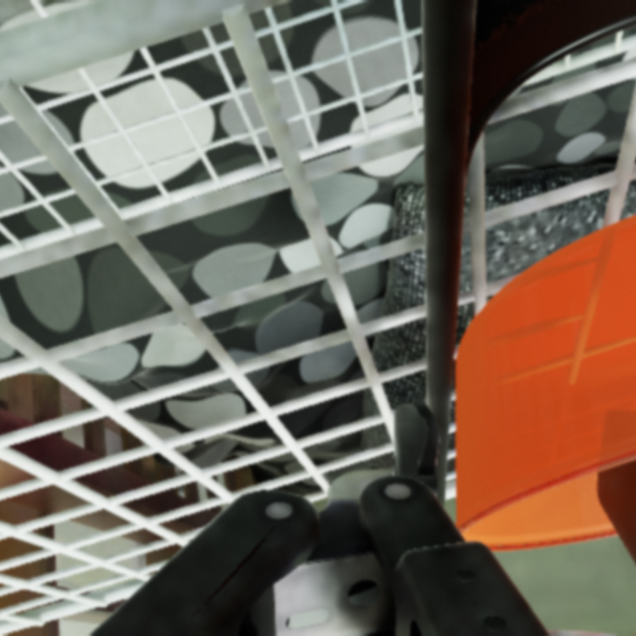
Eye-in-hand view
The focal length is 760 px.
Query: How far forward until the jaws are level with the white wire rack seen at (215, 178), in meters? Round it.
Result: Approximately 0.24 meters
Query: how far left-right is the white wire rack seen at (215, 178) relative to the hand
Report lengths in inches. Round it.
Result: Left 4 inches
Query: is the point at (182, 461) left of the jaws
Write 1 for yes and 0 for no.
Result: 1
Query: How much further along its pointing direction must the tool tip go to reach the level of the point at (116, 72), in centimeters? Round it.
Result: Approximately 37 centimeters
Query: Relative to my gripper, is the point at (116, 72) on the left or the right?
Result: Left
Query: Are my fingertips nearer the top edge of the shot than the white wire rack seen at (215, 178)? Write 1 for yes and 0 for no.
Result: 0
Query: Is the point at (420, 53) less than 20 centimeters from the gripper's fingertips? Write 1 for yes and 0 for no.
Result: 0
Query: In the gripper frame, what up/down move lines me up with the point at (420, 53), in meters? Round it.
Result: Up 0.11 meters
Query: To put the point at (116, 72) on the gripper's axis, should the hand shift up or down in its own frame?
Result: Up
